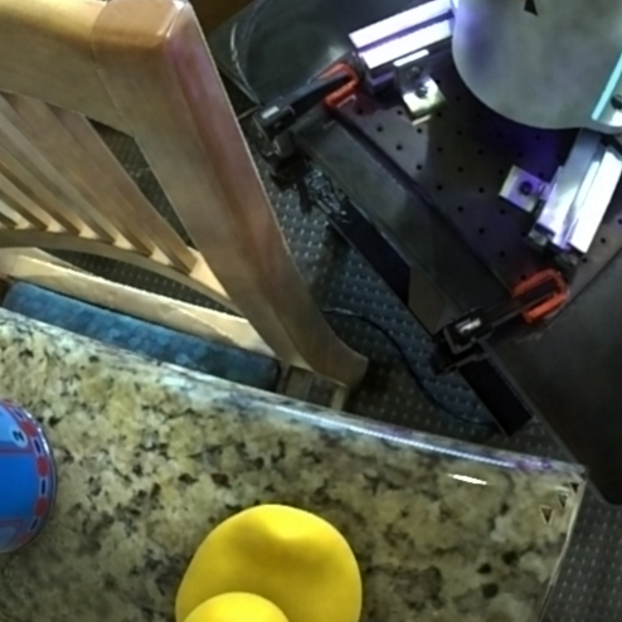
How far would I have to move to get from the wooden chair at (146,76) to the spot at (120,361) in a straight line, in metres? Roughly 0.118m in a straight line.
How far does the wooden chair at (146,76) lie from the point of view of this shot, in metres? About 0.172m.
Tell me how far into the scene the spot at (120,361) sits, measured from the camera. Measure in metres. Approximately 0.215m.
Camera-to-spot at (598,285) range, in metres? Approximately 0.403m.
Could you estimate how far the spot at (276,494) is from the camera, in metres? 0.188m.
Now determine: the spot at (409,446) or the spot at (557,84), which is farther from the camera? I'd go with the spot at (557,84).
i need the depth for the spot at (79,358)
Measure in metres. I'd say 0.216m.
